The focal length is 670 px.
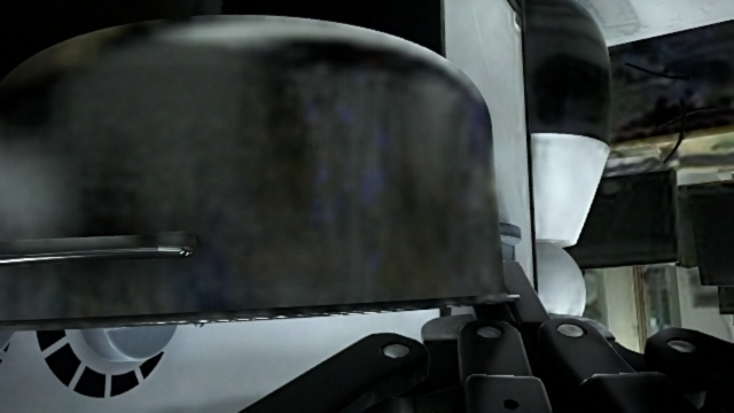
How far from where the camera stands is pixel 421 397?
116mm

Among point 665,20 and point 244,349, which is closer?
point 244,349

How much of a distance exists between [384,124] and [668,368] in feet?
0.212

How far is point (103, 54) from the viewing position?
0.109 meters

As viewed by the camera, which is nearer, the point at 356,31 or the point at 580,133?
the point at 356,31

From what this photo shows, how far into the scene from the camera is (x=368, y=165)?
0.363 ft

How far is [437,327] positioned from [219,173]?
5.9cm

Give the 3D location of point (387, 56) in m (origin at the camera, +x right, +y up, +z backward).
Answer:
(0.004, 0.026, -0.117)

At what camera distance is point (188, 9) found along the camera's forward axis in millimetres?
315

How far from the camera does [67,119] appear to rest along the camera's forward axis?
0.109 metres

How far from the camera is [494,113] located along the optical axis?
0.723 metres

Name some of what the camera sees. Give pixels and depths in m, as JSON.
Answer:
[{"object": "metal pot", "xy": [320, 152], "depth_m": 0.107}]

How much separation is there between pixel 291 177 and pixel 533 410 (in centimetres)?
5.0

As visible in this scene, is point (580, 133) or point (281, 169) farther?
point (580, 133)

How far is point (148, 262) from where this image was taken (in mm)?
102

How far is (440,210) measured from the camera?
0.119 m

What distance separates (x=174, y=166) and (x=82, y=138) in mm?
17

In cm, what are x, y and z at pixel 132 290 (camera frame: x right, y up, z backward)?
(-3.6, -1.3, -10.2)
